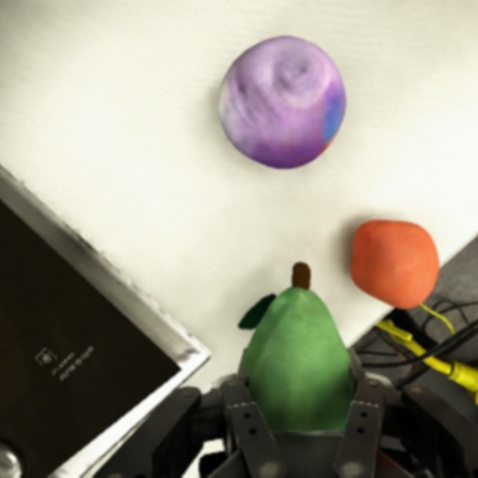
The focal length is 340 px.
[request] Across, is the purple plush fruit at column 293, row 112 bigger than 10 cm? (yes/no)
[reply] No.
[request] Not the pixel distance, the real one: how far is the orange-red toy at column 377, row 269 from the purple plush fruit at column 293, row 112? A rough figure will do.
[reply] 9 cm or so.
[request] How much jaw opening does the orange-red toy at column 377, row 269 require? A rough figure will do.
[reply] Just about 5 cm.
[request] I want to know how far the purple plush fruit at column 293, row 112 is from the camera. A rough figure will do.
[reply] 15 cm from the camera.
